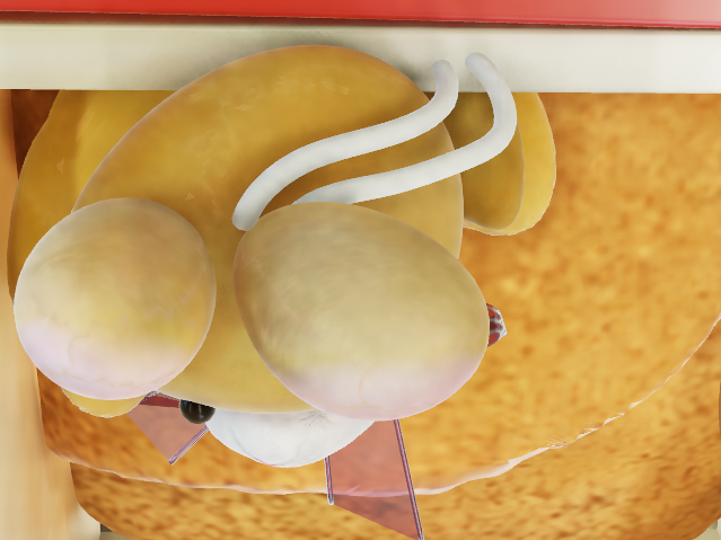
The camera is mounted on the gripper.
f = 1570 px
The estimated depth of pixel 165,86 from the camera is 0.13m.
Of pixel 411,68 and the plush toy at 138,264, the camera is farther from pixel 411,68.
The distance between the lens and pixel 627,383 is 0.19m.
